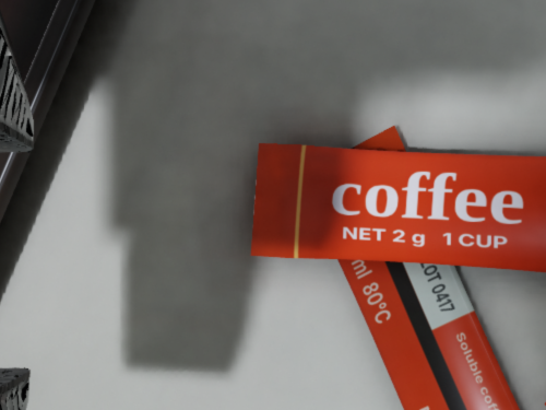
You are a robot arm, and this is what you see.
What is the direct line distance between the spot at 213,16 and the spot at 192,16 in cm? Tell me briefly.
~0.5 centimeters

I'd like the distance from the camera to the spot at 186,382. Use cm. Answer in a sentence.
The camera is 25.7 centimeters from the spot at 186,382.

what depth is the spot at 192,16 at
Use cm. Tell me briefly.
26.0 centimeters, roughly.

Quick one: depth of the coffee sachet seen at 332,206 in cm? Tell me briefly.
About 23.2 centimeters.

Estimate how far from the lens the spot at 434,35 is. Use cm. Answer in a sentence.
It's 23.4 centimeters away.

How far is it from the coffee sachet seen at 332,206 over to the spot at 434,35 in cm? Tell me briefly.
approx 4.4 centimeters

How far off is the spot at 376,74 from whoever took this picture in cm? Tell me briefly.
Roughly 24.0 centimeters from the viewpoint.

